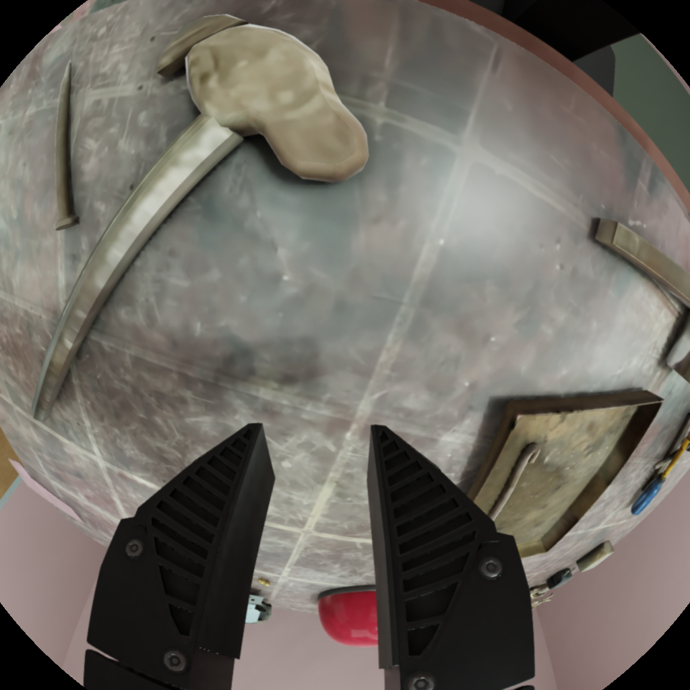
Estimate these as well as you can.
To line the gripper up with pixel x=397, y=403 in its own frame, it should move 1.5 inches right and 1.2 inches down.
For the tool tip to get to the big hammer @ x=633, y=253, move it 6.6 inches right, 2.8 inches up and 1.9 inches forward.
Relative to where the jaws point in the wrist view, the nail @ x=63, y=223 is 3.5 inches up.
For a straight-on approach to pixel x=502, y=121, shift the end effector 3.2 inches right and 4.8 inches up.
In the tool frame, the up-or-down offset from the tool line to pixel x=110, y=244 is 2.7 inches up.
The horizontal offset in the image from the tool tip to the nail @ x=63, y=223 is 5.9 inches left.
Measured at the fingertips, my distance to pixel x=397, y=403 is 3.3 inches.
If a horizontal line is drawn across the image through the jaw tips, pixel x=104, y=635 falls below it.
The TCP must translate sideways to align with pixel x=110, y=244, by 3.9 inches left.
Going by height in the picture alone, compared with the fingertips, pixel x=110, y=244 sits higher.
